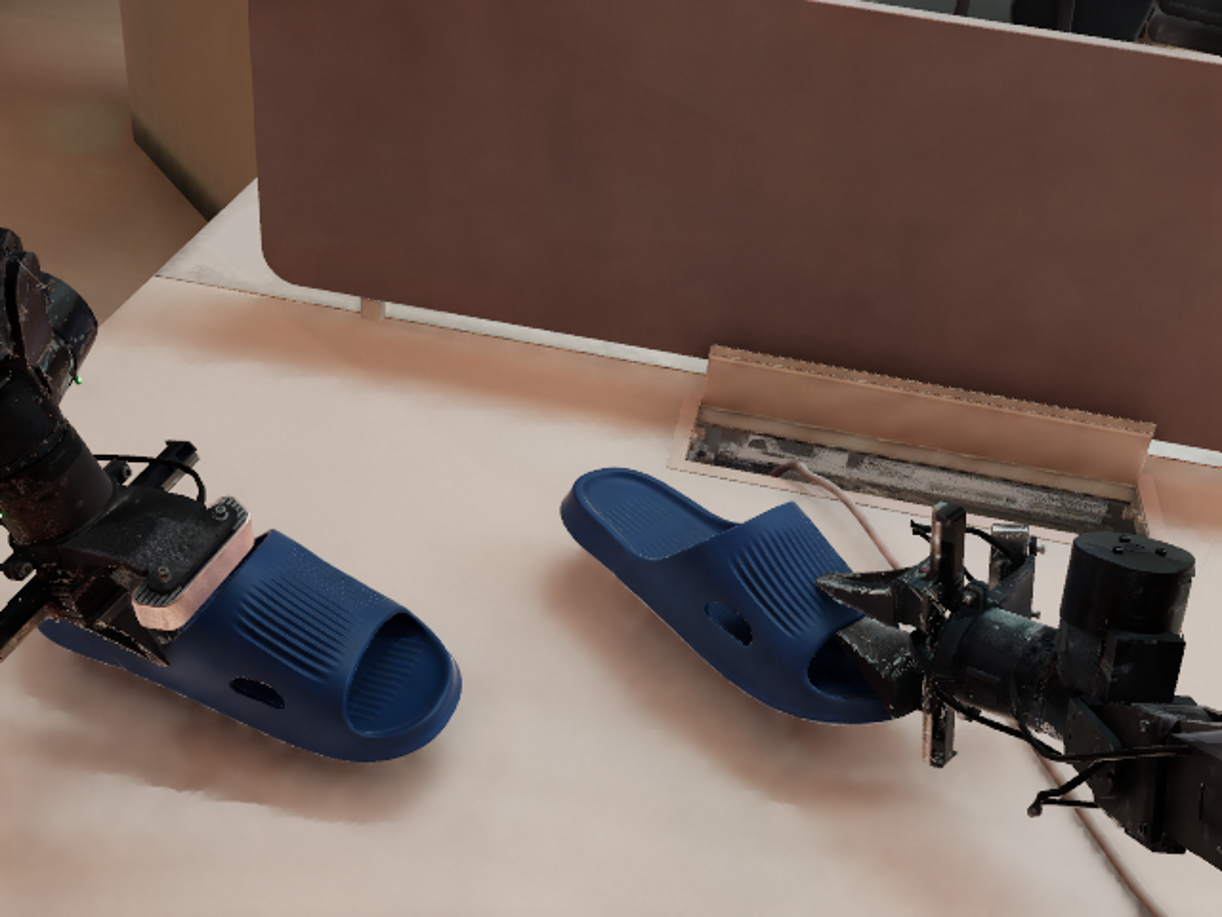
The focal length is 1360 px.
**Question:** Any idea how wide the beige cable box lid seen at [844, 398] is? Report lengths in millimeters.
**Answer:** 67 mm

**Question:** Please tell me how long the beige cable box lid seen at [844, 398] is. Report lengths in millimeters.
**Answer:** 372 mm

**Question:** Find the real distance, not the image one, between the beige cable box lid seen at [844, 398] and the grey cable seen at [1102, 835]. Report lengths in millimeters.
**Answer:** 451 mm

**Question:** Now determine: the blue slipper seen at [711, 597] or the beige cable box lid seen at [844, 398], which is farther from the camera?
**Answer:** the beige cable box lid

